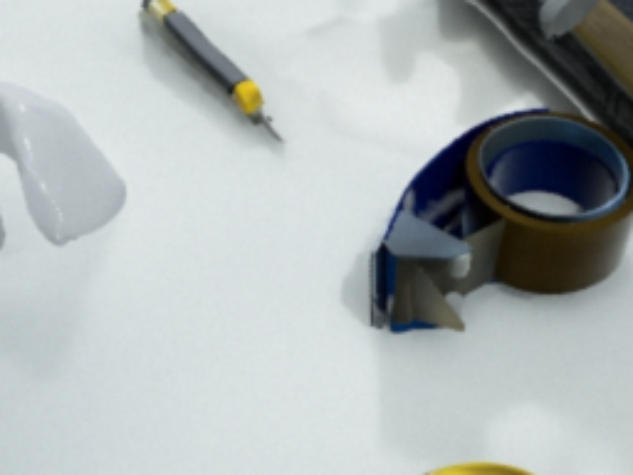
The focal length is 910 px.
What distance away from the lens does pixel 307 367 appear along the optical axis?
1.493 ft

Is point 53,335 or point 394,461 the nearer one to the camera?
point 394,461

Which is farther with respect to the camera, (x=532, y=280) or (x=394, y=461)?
(x=532, y=280)

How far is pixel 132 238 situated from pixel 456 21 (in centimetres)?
29.2

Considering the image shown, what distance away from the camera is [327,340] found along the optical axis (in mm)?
466

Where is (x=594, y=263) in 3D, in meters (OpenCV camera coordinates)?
(0.143, 0.013, 0.454)

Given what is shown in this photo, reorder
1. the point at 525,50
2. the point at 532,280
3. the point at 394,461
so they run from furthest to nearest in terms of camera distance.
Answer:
the point at 525,50
the point at 532,280
the point at 394,461

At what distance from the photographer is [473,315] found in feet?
1.546

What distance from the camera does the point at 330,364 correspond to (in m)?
0.455

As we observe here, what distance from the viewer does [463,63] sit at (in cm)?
61.9

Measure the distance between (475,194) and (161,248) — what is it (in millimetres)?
178

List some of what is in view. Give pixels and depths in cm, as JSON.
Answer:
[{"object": "blue tape dispenser", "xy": [431, 298], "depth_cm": 43.8}, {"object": "brown tape roll", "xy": [594, 256], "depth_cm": 44.9}]

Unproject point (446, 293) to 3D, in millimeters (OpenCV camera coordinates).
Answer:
(67, 28, 461)

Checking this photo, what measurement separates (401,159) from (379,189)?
30 millimetres

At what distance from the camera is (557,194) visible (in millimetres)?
524

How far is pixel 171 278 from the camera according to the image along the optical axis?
19.65 inches

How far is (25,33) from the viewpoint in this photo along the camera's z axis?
662 millimetres

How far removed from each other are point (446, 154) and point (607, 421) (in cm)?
15.7
